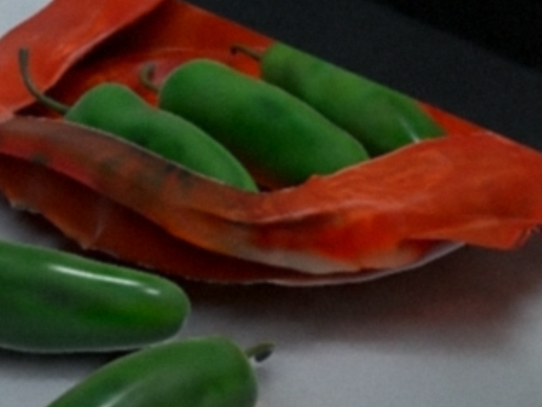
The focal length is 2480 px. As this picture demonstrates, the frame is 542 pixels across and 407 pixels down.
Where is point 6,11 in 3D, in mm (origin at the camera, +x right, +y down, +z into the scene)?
(-125, -90, 1166)

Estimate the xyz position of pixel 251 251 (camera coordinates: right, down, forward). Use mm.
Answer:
(-7, 17, 858)

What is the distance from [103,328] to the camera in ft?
2.762

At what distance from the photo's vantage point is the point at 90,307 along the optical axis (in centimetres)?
84.1

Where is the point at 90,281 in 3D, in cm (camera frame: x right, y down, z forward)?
(-6.1, 2.7, 84.3)

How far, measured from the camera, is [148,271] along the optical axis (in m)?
0.921

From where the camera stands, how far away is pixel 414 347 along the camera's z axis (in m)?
0.870

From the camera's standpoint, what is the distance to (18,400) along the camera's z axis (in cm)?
83.2

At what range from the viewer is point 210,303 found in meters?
0.898

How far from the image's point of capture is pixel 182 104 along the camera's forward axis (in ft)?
3.246

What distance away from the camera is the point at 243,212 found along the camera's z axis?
0.861 metres

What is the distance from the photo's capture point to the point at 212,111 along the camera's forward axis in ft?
3.204

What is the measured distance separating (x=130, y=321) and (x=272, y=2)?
500 millimetres
